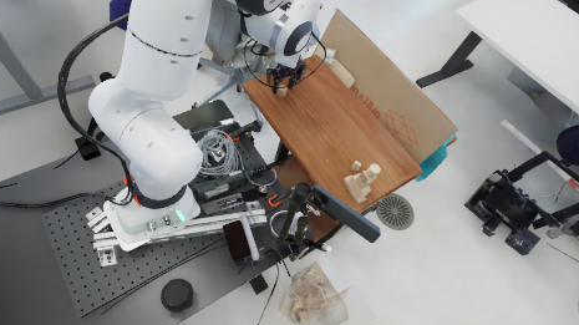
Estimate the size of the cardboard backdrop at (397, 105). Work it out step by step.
Actual size ≈ 59.6 cm
Opposite edges: (324, 32), (438, 146)
Apparent size = sqrt((438 - 324)^2 + (146 - 32)^2) = 161 px
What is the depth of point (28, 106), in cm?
187.5
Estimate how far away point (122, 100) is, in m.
0.527
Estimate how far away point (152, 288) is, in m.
0.841
